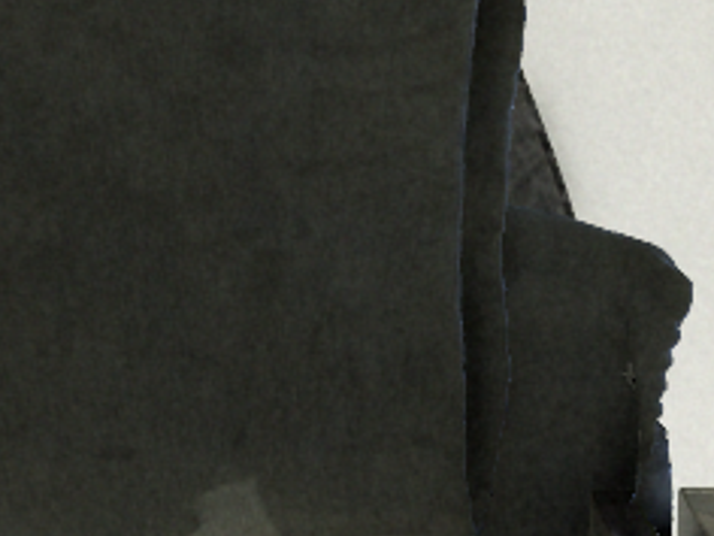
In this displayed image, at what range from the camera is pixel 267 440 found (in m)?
0.193

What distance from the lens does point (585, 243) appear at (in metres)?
0.159

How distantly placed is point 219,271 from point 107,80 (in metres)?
0.036

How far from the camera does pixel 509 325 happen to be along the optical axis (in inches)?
6.64

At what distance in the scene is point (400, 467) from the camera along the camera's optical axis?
182 mm

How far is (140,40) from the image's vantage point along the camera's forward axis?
0.585 ft

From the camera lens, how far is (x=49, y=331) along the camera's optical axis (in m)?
0.209

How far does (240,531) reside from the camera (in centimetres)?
20.6

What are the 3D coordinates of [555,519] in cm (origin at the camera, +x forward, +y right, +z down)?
(17.5, 3.5, 4.4)

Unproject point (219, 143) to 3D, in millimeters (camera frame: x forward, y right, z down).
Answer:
(179, -22, -20)

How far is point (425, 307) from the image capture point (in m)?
0.171

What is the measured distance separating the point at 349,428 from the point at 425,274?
0.034m

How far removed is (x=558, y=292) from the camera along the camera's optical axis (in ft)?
0.536

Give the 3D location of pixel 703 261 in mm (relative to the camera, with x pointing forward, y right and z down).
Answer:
(360, 125, -3)
